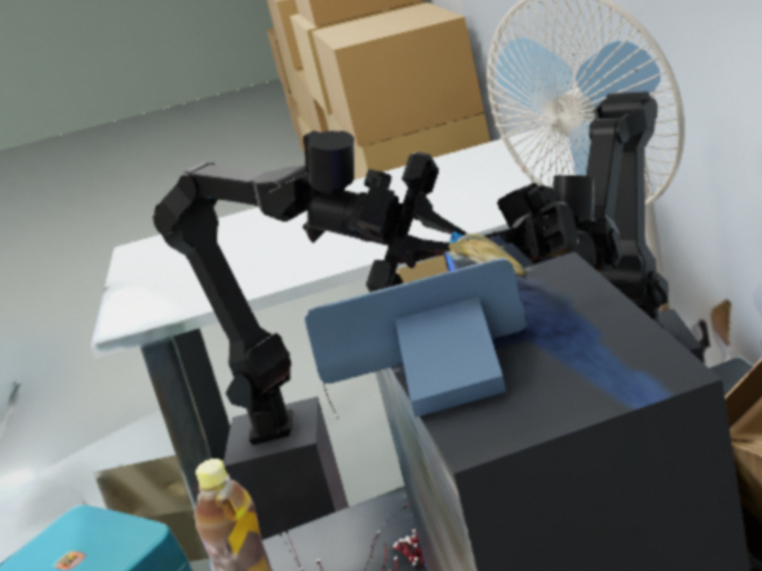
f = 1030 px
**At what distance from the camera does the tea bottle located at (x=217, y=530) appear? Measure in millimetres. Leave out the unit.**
1107

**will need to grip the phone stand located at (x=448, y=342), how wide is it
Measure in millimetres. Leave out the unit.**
76

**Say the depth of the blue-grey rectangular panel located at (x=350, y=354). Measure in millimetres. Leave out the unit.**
911

